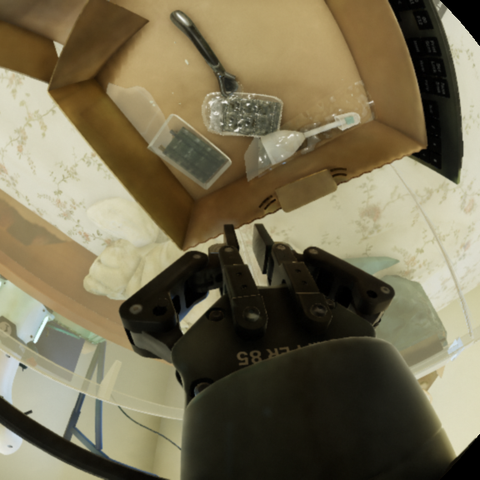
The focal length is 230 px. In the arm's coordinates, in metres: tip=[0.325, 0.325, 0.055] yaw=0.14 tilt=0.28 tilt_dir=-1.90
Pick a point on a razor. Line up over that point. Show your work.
Razor: at (229, 86)
Going straight down, the gripper lands at: (240, 167)
Error right in the image ≈ -0.016 m
Error up in the image ≈ 0.099 m
Image right, in the arm's axes = (cos(yaw), sin(yaw)) = (cos(0.14), sin(0.14)) = (0.990, 0.140)
Image up, in the arm's axes = (-sin(yaw), cos(yaw)) = (-0.140, 0.990)
Move = error right × image right + error up × image up = -0.016 × (0.990, 0.140) + 0.099 × (-0.140, 0.990) = (-0.030, 0.096) m
New position = tip + move = (0.325, 0.325) + (-0.030, 0.096) = (0.295, 0.421) m
Distance to move = √((-0.030)² + 0.096²) = 0.101 m
Lined up already (within 0.02 m)? 0.101 ≥ 0.02, so no
